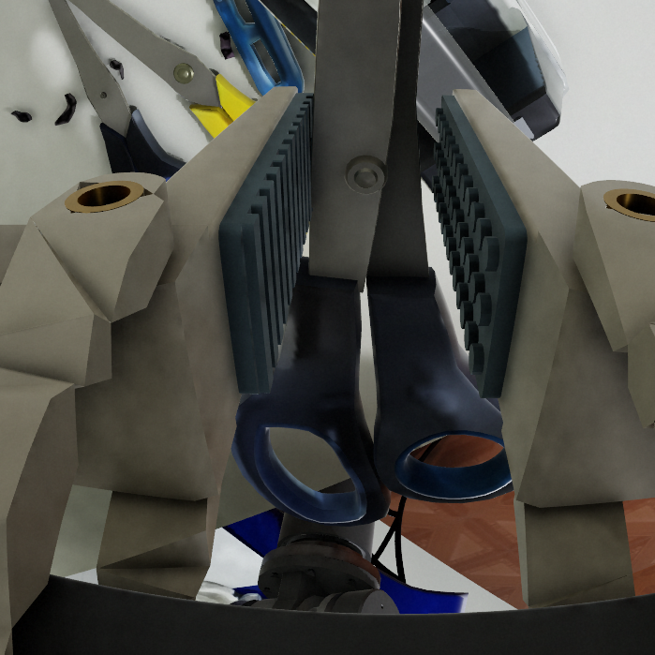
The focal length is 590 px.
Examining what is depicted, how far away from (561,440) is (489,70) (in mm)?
174

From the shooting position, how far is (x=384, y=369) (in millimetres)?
122

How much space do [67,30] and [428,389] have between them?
0.824 feet

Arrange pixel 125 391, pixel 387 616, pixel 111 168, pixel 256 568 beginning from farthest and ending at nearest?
pixel 256 568
pixel 111 168
pixel 125 391
pixel 387 616

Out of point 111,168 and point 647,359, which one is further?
point 111,168

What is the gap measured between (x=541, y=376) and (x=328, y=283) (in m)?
0.068

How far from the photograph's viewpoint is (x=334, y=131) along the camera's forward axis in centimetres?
8.7

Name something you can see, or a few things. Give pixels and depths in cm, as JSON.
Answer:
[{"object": "yellow scissors", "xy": [222, 98], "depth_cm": 25.8}]

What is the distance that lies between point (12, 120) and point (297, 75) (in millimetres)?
172

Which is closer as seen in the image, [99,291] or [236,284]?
[99,291]

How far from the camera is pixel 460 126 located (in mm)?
74

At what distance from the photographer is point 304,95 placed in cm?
9.1

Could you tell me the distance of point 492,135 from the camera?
0.068m

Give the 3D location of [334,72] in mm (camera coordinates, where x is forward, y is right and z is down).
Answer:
(80, 1, -37)

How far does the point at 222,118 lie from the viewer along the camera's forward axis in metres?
0.264

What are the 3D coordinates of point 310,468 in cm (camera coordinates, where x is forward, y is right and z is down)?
(43.9, -1.3, 10.6)

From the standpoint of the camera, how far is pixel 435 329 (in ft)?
0.368

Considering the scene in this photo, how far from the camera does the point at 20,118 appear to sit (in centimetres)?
28.5
